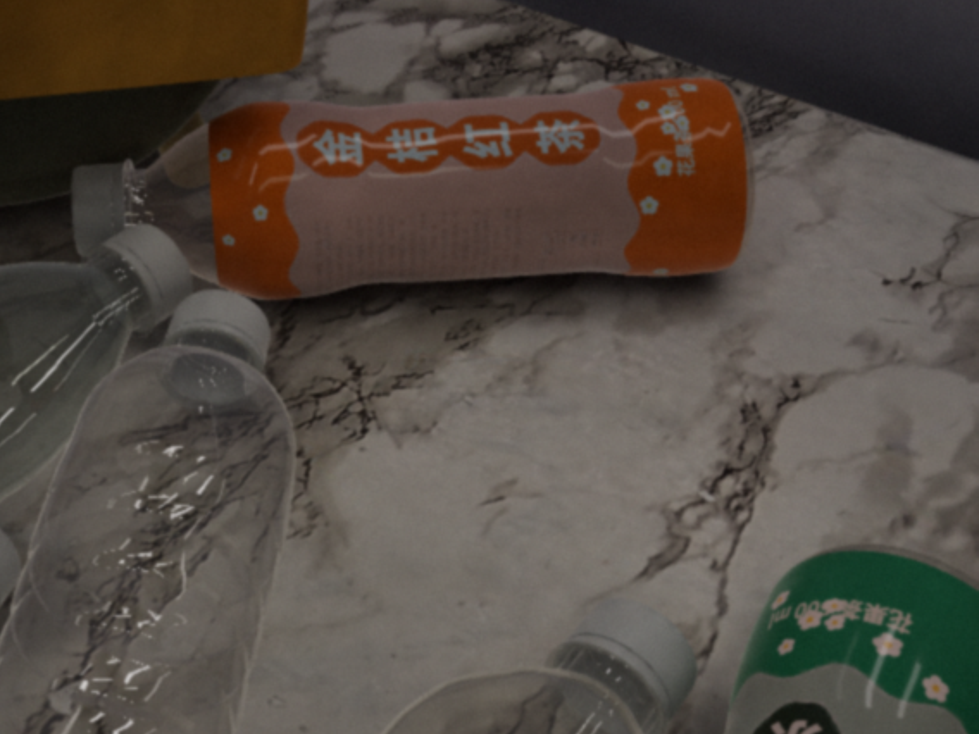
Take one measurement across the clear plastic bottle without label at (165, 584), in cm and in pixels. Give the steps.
Real span ~ 6.1 cm
Edge pixels: (33, 537), (263, 620)
Apparent span = sqrt((263 - 33)**2 + (620 - 537)**2) = 245 px
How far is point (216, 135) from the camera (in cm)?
51.5
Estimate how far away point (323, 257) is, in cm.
51.1
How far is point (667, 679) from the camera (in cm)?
37.2
